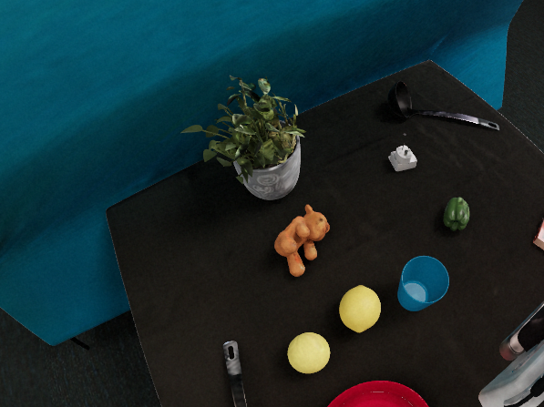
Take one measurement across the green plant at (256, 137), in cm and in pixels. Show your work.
True size ≈ 19.6 cm
Edge pixels: (217, 103), (298, 174)
Size in pixels = √((298 - 217)² + (174 - 103)²) = 108 px
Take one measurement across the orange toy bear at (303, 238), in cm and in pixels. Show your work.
True size ≈ 10.2 cm
Edge pixels: (287, 259), (322, 214)
Size in pixels = √((322 - 287)² + (259 - 214)²) = 57 px
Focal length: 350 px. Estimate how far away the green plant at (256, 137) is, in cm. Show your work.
Distance from the camera = focal length · true size / size in pixels = 350 · 19.6 / 108 = 63.5 cm
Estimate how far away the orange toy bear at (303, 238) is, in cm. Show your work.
Distance from the camera = focal length · true size / size in pixels = 350 · 10.2 / 57 = 62.6 cm
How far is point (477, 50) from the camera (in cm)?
97.8
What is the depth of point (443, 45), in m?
0.894
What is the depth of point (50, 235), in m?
0.748
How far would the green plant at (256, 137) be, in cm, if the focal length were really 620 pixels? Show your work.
Distance from the camera = focal length · true size / size in pixels = 620 · 19.6 / 108 = 112.5 cm
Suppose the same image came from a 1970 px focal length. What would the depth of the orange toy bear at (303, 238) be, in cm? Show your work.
Distance from the camera = focal length · true size / size in pixels = 1970 · 10.2 / 57 = 352.5 cm
